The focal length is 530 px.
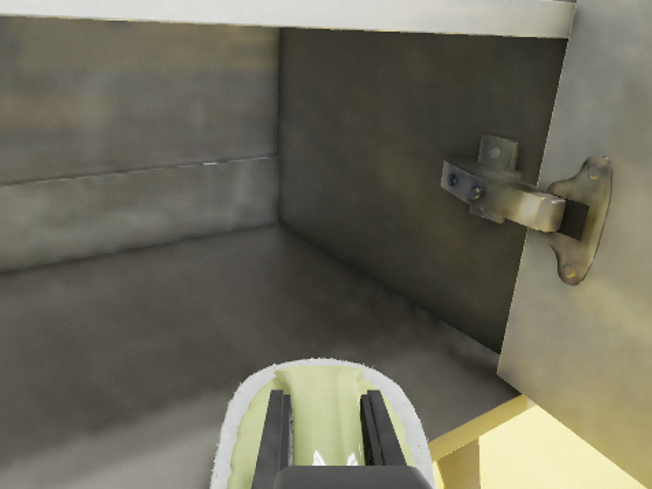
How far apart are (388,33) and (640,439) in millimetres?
277

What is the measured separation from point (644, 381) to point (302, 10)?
206mm

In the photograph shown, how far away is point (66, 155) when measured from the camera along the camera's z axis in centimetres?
40.0

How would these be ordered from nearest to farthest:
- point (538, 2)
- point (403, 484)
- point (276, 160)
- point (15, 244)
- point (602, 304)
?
point (403, 484)
point (538, 2)
point (602, 304)
point (15, 244)
point (276, 160)

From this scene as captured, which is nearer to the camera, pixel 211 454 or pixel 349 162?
pixel 211 454

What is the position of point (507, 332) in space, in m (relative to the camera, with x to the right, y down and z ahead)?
(0.100, 0.049, 0.297)

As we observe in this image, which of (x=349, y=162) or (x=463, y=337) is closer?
(x=463, y=337)

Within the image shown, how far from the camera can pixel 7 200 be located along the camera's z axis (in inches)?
15.01

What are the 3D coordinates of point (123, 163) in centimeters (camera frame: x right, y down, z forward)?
(-16.7, -6.7, 42.8)

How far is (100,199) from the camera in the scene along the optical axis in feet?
1.38

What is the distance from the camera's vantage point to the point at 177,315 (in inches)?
13.91

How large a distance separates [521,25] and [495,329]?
0.18 m

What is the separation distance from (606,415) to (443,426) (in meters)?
0.07

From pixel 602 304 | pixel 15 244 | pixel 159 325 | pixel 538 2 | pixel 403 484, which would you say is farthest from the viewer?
pixel 15 244

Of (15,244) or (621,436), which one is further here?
(15,244)

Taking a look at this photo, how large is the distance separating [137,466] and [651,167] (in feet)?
0.82

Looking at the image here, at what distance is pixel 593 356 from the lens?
25.2cm

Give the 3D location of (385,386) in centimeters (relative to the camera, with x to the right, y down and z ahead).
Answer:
(2.5, 6.0, 22.4)

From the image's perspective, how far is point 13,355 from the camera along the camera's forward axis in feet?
0.98

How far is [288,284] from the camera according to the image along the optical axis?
16.03 inches

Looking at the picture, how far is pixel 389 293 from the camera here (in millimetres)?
402

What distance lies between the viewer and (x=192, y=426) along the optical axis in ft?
0.84

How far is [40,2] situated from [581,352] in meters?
0.26
